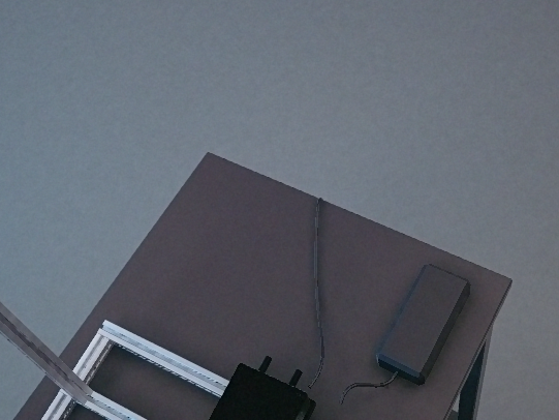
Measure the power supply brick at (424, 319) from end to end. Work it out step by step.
Physical span ≈ 14.0 cm
Opposite edges: (398, 372), (449, 272)
Span in the image = sqrt((449 - 398)^2 + (372 - 272)^2) = 112 px
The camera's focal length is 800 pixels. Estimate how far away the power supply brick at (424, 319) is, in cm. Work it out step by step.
Depth = focal length * physical span / span in the image = 800 * 14.0 / 112 = 100.0 cm
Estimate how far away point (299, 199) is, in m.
1.117
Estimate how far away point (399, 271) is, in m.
1.034
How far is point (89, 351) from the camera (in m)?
1.012
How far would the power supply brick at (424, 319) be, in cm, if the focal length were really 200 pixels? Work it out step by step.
Depth = focal length * physical span / span in the image = 200 * 14.0 / 112 = 25.0 cm
